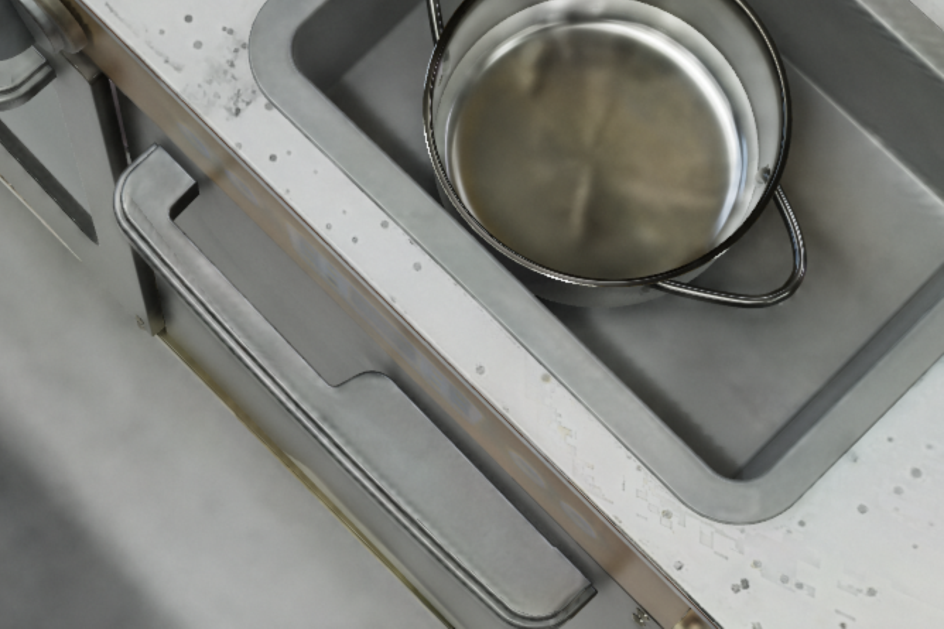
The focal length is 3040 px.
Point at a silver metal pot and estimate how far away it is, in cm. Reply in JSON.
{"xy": [642, 161], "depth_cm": 112.6}
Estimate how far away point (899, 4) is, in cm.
107.0
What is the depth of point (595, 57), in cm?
113.8
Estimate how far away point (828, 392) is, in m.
1.078
